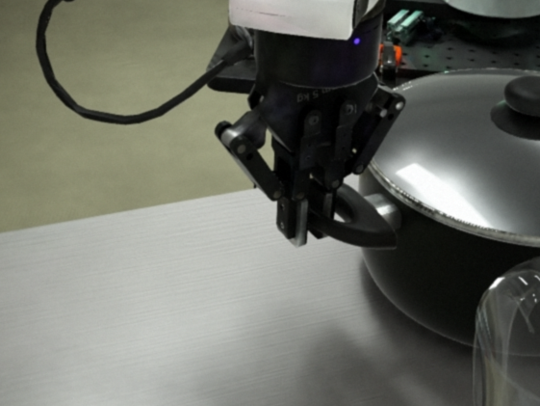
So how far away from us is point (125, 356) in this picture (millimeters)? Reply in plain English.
Approximately 744 mm.
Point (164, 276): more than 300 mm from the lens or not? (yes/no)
yes
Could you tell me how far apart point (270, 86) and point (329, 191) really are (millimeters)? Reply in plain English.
Around 99 mm, point to point.
